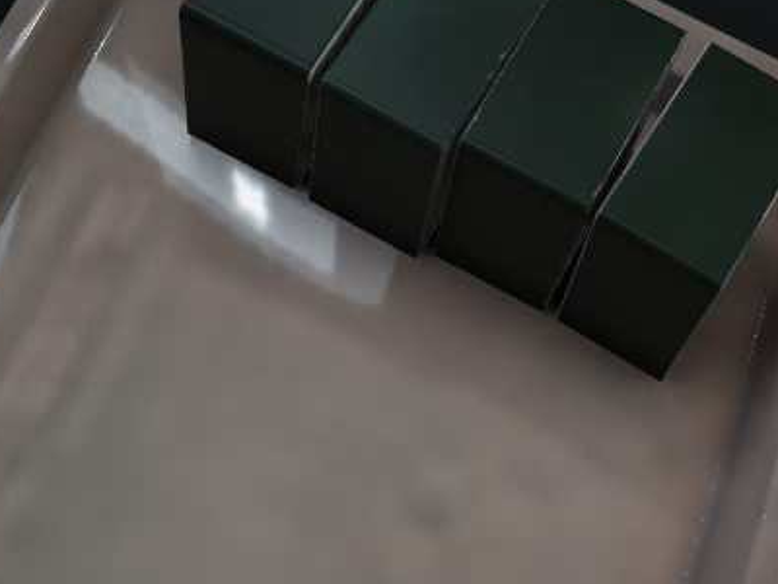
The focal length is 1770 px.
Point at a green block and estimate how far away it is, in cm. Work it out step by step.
Pixel: (504, 197)
Edge pixels: (473, 276), (627, 0)
Size in the image = √((627 − 473)² + (276 − 0)²) = 316 px
Actual size ≈ 5.1 cm
Depth = focal length × actual size / size in the image = 1770 × 5.1 / 316 = 28.6 cm
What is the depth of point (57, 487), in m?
0.270
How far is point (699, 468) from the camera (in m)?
0.287
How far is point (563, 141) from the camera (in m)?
0.265
